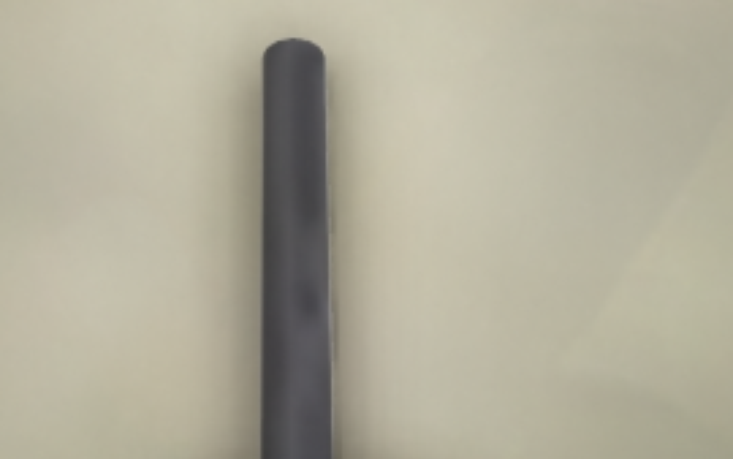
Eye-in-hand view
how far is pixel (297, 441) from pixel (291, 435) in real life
0.1 centimeters
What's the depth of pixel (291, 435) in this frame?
16.4 centimeters
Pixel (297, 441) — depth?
16.4 centimeters
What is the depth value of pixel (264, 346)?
17.1 centimeters
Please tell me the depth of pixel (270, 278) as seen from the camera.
17.5 centimeters
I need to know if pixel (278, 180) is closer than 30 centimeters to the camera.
yes
